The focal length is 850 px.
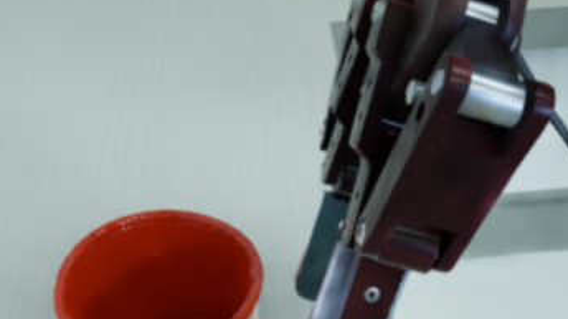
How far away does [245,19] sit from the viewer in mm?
706

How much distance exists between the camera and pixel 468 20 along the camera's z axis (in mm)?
199

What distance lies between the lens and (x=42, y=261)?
50.0cm

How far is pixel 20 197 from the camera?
545mm

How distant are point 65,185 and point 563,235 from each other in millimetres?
652

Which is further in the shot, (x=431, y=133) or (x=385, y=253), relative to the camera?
(x=385, y=253)

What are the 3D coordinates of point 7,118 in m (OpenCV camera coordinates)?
(-0.194, -0.029, 0.612)

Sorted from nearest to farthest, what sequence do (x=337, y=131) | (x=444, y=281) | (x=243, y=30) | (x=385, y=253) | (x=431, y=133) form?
(x=431, y=133) < (x=385, y=253) < (x=337, y=131) < (x=243, y=30) < (x=444, y=281)

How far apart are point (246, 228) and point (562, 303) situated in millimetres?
532

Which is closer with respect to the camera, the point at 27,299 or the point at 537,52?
the point at 27,299

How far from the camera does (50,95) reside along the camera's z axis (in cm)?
63.2

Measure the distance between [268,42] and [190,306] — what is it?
29.1 cm

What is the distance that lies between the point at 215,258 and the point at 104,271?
52mm

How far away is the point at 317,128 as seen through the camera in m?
0.586

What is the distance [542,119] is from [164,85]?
48.0 cm

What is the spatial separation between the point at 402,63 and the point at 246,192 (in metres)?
0.327

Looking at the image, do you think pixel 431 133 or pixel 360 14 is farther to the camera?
pixel 360 14

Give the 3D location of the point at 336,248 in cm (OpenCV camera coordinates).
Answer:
(1.5, 2.5, 23.8)

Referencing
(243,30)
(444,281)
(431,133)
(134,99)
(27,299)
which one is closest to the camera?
(431,133)

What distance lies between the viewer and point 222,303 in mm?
431

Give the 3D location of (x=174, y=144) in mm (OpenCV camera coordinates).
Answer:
(-74, -10, 579)

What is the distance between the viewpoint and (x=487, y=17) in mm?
201

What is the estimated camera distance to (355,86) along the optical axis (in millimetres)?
255
